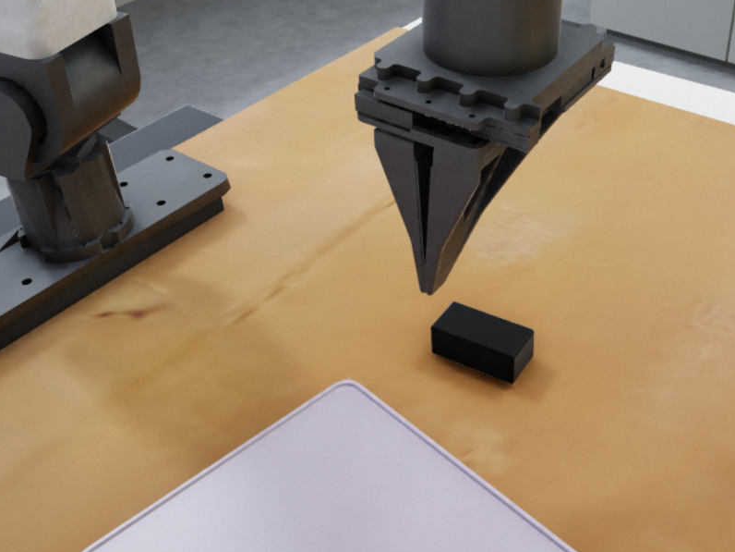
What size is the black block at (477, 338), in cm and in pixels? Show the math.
Physical span ≈ 5.4 cm
Endpoints: (435, 322), (529, 359)
Apparent span = sqrt((529 - 435)^2 + (359 - 322)^2) = 101 px
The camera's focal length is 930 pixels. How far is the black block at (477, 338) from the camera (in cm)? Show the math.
Distance from the camera = focal length * physical span / apparent span = 930 * 5.4 / 101 = 49.7 cm
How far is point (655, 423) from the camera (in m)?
0.465
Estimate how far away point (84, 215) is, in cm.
55.3
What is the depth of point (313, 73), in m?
0.808
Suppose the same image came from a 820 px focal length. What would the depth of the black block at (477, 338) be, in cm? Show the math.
Distance from the camera = focal length * physical span / apparent span = 820 * 5.4 / 101 = 43.8 cm
